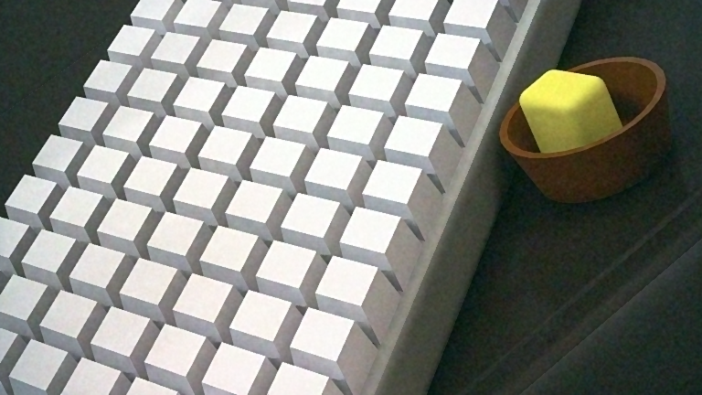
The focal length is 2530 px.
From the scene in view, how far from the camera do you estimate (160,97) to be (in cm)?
67.6

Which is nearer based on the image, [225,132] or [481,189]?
[481,189]

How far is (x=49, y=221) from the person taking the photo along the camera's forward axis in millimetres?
650

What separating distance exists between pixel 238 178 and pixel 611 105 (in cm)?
9.5

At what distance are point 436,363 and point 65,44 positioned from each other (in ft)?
0.948

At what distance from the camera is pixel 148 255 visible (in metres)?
0.615

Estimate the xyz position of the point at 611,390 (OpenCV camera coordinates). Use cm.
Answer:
(5.8, 4.3, 55.9)

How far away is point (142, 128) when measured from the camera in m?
0.664

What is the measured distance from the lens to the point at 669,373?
0.568 metres

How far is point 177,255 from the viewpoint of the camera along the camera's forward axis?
1.959 ft

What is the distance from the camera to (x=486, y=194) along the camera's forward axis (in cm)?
60.0

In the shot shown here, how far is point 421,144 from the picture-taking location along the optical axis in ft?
1.946

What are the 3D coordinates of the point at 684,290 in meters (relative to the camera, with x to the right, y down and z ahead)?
(0.075, 0.021, 0.566)

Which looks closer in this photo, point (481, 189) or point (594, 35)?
point (481, 189)

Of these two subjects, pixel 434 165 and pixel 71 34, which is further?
pixel 71 34

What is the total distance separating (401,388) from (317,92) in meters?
0.124

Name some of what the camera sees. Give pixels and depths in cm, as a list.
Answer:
- brown dish (607,165): 58.6 cm

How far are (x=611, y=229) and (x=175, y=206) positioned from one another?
11.1 cm
